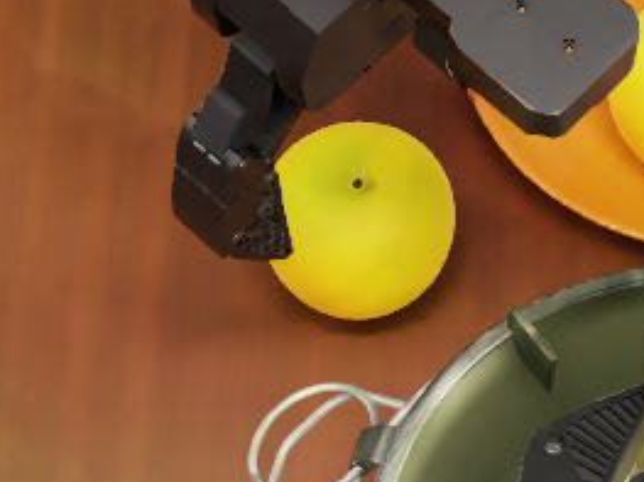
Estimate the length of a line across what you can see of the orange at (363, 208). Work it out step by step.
True span: about 7.4 cm
Opposite edges: (358, 320), (368, 122)
Span in the image = sqrt((368 - 358)^2 + (320 - 122)^2) = 198 px
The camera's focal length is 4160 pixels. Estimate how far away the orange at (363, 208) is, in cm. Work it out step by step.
Distance from the camera = focal length * true span / span in the image = 4160 * 7.4 / 198 = 155.5 cm
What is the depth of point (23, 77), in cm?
161.5
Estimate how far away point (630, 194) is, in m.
1.59
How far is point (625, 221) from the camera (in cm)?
157.8
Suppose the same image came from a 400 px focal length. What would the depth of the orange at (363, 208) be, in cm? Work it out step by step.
Distance from the camera = focal length * true span / span in the image = 400 * 7.4 / 198 = 14.9 cm
